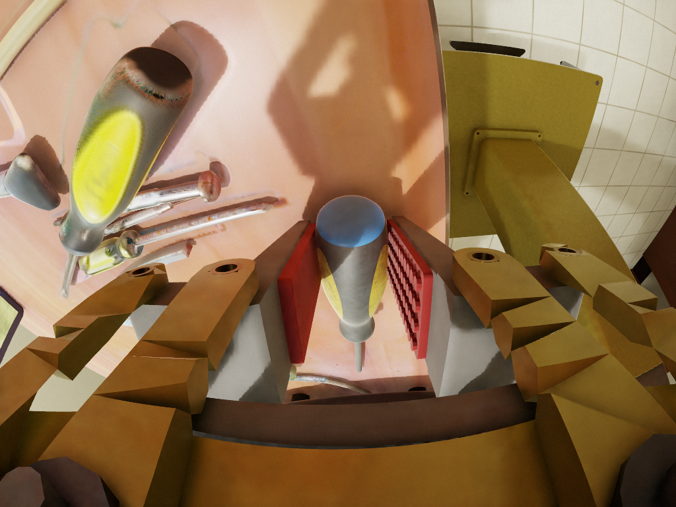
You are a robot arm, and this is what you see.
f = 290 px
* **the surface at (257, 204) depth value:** 10.2 centimetres
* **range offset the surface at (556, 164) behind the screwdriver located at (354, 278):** 47.1 centimetres
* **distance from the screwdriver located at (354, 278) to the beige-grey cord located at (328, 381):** 20.7 centimetres
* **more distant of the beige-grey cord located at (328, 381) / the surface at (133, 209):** the beige-grey cord located at (328, 381)
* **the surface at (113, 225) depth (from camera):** 10.6 centimetres
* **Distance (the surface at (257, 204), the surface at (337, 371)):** 20.6 centimetres
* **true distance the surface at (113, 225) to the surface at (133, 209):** 2.5 centimetres
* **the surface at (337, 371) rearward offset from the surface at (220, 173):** 16.5 centimetres
